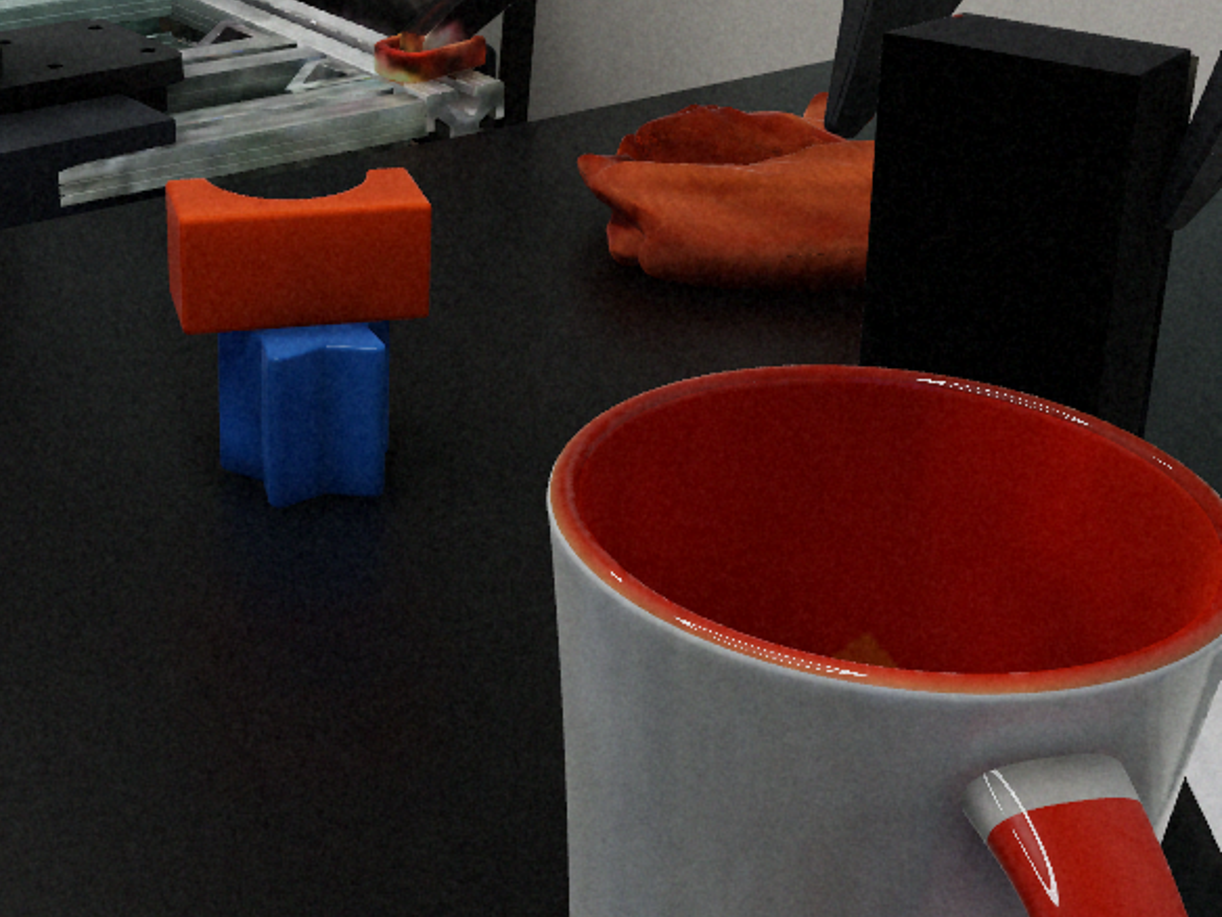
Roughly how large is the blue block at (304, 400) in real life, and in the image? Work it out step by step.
Actual size ≈ 4.2 cm
Edge pixels: (302, 326), (307, 500)
Size in pixels = √((307 − 302)² + (500 − 326)²) = 174 px
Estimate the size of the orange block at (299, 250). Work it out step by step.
Actual size ≈ 6.3 cm
Edge pixels: (167, 258), (430, 244)
Size in pixels = √((430 − 167)² + (258 − 244)²) = 263 px
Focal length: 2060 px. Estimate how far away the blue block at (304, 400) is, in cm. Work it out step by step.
Depth = focal length × actual size ÷ size in pixels = 2060 × 4.2 ÷ 174 = 49.7 cm
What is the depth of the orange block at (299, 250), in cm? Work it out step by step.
Depth = focal length × actual size ÷ size in pixels = 2060 × 6.3 ÷ 263 = 49.3 cm
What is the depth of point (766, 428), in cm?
30.8
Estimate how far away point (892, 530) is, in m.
0.31
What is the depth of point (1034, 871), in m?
0.23
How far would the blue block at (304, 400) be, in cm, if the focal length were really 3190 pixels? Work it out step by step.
Depth = focal length × actual size ÷ size in pixels = 3190 × 4.2 ÷ 174 = 77.0 cm
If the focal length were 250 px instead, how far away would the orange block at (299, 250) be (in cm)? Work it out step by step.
Depth = focal length × actual size ÷ size in pixels = 250 × 6.3 ÷ 263 = 6.0 cm
